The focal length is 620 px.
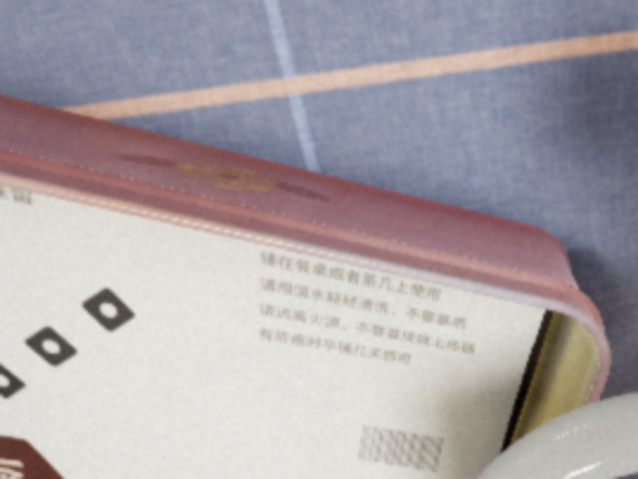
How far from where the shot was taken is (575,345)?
117mm

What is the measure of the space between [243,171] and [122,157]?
2.1cm

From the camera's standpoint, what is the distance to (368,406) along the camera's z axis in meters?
0.157

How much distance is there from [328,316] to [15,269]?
0.233ft

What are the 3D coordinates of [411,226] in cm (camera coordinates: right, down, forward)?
(1.8, -0.3, 12.2)

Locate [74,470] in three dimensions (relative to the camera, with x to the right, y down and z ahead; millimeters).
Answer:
(-65, 64, 180)

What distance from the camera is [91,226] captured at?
6.18 inches

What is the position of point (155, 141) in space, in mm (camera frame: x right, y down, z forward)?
(-31, -19, 147)

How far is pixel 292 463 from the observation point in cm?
16.6

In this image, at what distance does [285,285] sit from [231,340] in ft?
0.068

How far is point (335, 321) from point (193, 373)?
0.039 metres

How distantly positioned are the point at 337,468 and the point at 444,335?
0.049 metres

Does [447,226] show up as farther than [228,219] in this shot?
Yes

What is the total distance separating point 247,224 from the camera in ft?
0.346

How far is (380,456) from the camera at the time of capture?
160mm

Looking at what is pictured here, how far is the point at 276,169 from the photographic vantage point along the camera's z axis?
14.4cm

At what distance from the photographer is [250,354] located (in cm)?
15.8

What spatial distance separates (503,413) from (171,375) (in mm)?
84

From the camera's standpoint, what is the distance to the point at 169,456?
0.172 metres
